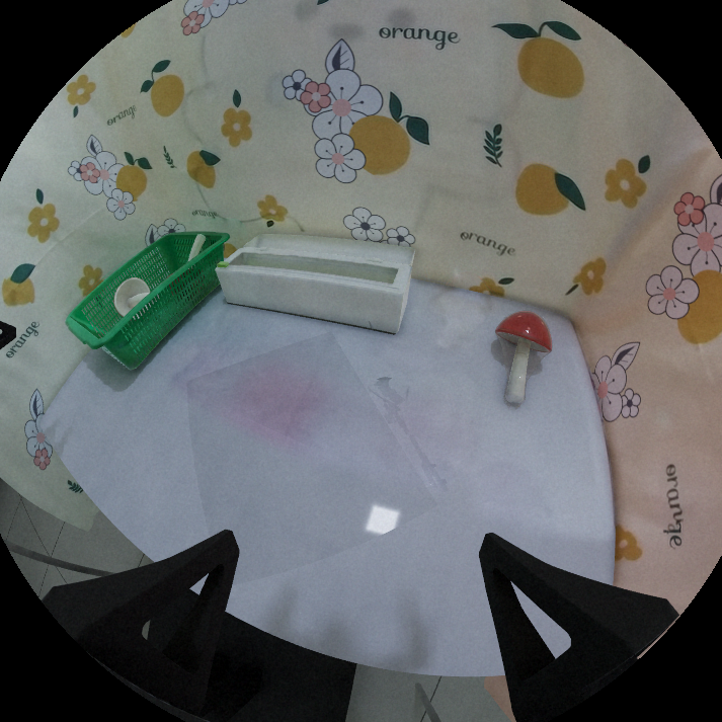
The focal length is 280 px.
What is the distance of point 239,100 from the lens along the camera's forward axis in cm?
27.9

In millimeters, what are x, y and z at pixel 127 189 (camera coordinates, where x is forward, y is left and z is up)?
(406, 553, 398)

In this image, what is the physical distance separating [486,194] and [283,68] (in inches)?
14.14

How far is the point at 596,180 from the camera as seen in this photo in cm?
23.6

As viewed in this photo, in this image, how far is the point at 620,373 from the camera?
0.288 metres

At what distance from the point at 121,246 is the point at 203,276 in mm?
273

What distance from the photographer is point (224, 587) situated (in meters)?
0.072

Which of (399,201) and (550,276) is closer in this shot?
(399,201)

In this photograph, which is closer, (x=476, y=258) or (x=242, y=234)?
(x=476, y=258)

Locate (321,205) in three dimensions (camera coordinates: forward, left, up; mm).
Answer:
(444, 72, 278)

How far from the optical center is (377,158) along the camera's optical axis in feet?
1.097

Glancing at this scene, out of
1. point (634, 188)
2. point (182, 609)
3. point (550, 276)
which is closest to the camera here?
point (634, 188)

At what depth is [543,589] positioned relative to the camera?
0.046 m

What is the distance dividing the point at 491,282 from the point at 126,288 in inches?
29.84

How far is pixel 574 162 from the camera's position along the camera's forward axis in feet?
0.764

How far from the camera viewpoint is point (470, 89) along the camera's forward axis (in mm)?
212

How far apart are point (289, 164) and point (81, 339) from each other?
45.7cm
